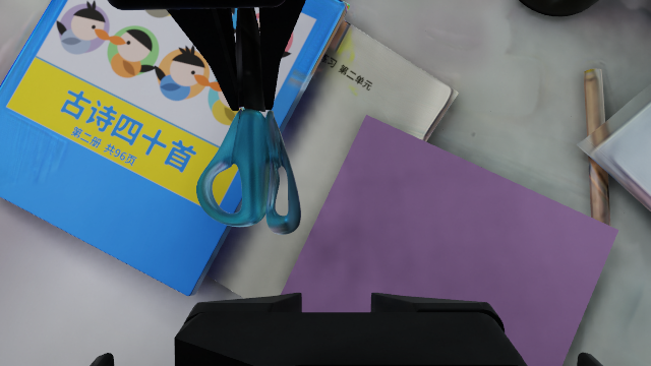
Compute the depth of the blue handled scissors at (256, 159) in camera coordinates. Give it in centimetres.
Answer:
24 centimetres.
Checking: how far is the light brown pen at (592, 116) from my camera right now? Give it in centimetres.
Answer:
34 centimetres.
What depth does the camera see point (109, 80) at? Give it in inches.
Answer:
13 inches.
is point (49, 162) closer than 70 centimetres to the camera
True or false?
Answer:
True.
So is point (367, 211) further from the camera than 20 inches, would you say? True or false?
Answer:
False.
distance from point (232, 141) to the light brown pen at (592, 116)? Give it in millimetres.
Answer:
247 millimetres.
